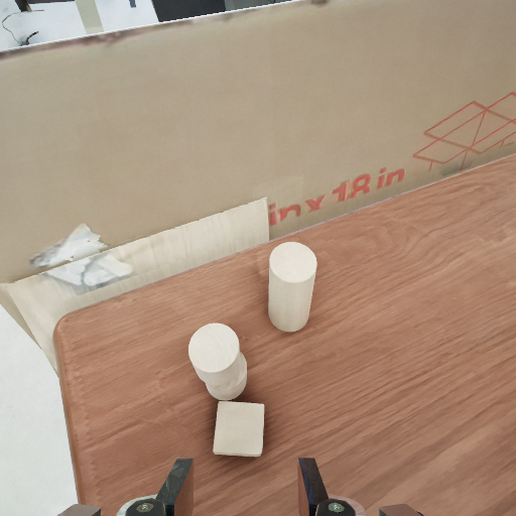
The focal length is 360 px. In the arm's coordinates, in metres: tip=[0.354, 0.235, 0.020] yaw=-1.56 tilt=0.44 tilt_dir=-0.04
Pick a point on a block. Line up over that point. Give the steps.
Block: pixel (236, 436)
Where the gripper would land: (246, 481)
Gap right in the picture ≈ -0.007 m
Gap up in the picture ≈ 0.022 m
Picture right, in the arm's axes = (cos(yaw), sin(yaw)) = (cos(-1.56), sin(-1.56)) = (0.011, -1.000)
Picture up, in the arm's axes = (-sin(yaw), cos(yaw)) = (1.000, 0.011)
Move = gap right · picture right + gap up · picture up = -0.007 · (0.011, -1.000) + 0.022 · (1.000, 0.011) = (0.022, 0.007) m
Goal = tip + move = (0.354, 0.235) + (0.022, 0.007) = (0.376, 0.242) m
Distance to move = √(0.022² + 0.007²) = 0.023 m
Lined up already (within 0.02 m)? 0.023 ≥ 0.02, so no
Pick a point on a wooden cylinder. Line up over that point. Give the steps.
Wooden cylinder: pixel (208, 353)
Where the gripper would land: (246, 481)
Gap right in the picture ≈ -0.022 m
Gap up in the picture ≈ 0.060 m
Picture right, in the arm's axes = (cos(yaw), sin(yaw)) = (cos(-1.56), sin(-1.56)) = (0.011, -1.000)
Picture up, in the arm's axes = (-sin(yaw), cos(yaw)) = (1.000, 0.011)
Move = gap right · picture right + gap up · picture up = -0.022 · (0.011, -1.000) + 0.060 · (1.000, 0.011) = (0.060, 0.023) m
Goal = tip + move = (0.354, 0.235) + (0.060, 0.023) = (0.414, 0.258) m
Distance to move = √(0.060² + 0.023²) = 0.064 m
Lined up already (within 0.02 m)? 0.064 ≥ 0.02, so no
